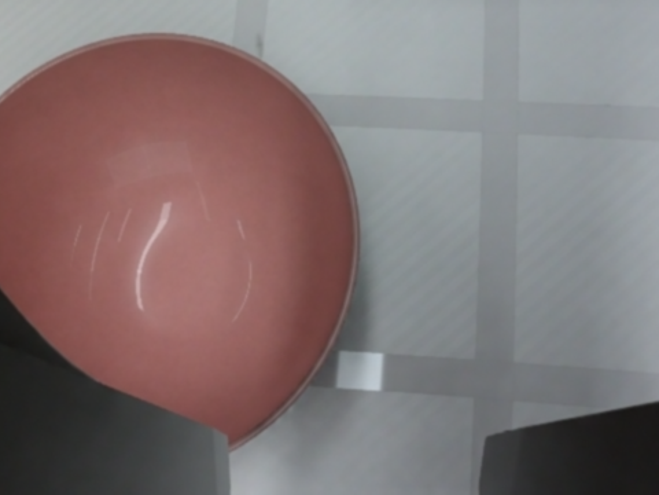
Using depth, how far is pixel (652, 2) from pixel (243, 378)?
Straight-line distance, pixel (652, 2) to pixel (243, 378): 19 centimeters.
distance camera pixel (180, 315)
Relative to the camera, pixel (180, 315) sits at a depth of 22 centimeters.
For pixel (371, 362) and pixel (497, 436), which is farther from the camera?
Looking at pixel (371, 362) and pixel (497, 436), the one further back is pixel (371, 362).
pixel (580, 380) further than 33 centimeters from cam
No.
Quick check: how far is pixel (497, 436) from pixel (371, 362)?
The segment joining pixel (497, 436) and pixel (371, 362) has a length of 11 centimeters.
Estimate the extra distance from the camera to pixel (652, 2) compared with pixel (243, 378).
The additional distance from the camera to pixel (652, 2), beyond pixel (243, 378), is 3 centimeters.
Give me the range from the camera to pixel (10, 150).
Pixel (10, 150) has a depth from the camera of 19 centimeters.
